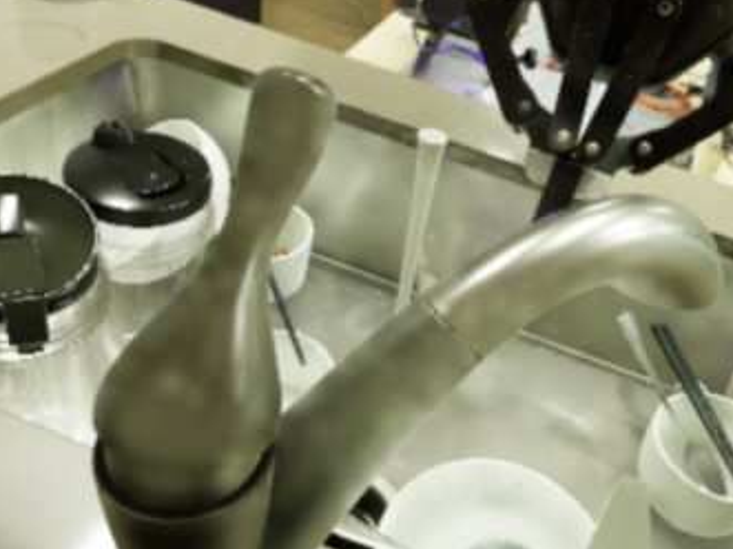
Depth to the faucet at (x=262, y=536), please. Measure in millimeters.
236 millimetres
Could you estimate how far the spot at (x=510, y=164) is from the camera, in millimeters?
625 millimetres
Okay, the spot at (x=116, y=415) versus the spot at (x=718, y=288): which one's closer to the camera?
The spot at (x=116, y=415)
